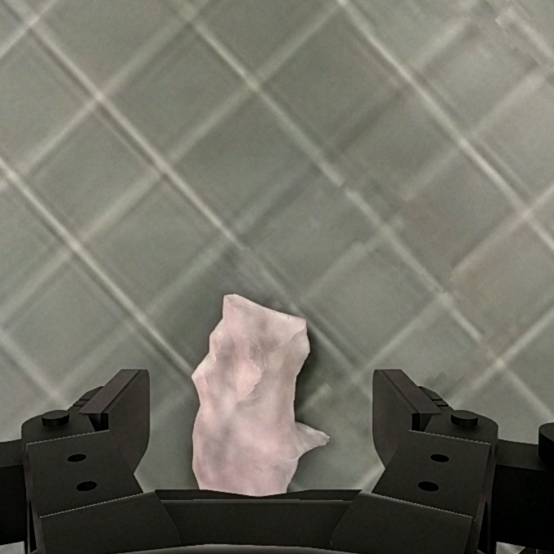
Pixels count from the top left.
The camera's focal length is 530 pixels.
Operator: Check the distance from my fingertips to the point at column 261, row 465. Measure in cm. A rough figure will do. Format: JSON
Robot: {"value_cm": 6}
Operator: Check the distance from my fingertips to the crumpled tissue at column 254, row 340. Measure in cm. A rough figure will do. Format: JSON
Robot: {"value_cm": 4}
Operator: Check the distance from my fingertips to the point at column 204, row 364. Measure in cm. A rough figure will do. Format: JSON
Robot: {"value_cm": 5}
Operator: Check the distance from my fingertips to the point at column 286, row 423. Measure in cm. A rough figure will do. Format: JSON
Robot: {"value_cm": 6}
